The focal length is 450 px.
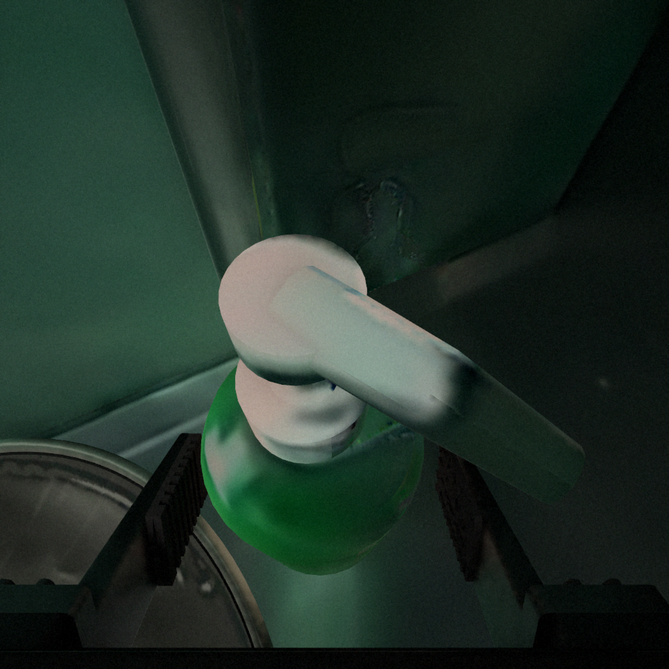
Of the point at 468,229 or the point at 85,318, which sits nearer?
the point at 85,318

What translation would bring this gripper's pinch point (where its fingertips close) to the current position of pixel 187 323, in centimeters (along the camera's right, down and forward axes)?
(-6.5, -5.0, 6.0)

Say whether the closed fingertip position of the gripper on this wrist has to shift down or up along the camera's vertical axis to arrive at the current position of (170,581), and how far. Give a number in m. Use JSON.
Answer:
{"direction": "down", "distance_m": 0.023}

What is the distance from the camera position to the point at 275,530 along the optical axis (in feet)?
0.385

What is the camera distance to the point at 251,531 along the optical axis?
0.123m

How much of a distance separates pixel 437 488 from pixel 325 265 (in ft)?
0.358

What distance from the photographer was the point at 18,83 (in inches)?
4.36

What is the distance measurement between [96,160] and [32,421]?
5.84 inches

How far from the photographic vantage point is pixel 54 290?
0.165 metres

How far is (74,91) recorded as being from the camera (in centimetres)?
11.8

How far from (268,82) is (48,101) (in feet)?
0.199

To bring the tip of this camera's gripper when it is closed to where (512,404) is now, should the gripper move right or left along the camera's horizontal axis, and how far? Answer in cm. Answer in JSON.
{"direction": "right", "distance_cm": 3.0}

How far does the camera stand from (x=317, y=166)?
0.176 meters

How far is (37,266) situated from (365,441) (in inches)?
4.91

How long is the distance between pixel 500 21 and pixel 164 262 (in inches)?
5.99

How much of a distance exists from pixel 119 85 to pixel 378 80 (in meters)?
0.084

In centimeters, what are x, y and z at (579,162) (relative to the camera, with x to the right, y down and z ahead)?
(14.5, -10.2, 26.9)

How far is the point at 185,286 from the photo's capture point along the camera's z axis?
19.5cm

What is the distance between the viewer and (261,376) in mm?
78

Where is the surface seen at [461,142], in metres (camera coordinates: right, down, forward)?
(0.057, -0.087, 0.205)

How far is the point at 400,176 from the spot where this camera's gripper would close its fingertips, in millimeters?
129

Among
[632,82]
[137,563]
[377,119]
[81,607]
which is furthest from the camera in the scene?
[632,82]

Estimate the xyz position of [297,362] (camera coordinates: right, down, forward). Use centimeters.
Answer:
(-0.6, 0.4, 7.0)

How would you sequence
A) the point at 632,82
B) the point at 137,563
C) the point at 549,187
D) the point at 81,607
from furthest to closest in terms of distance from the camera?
the point at 549,187 → the point at 632,82 → the point at 137,563 → the point at 81,607

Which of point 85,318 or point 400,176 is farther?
point 400,176

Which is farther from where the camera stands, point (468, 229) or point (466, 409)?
point (468, 229)

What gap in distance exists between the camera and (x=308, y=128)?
16.0 cm
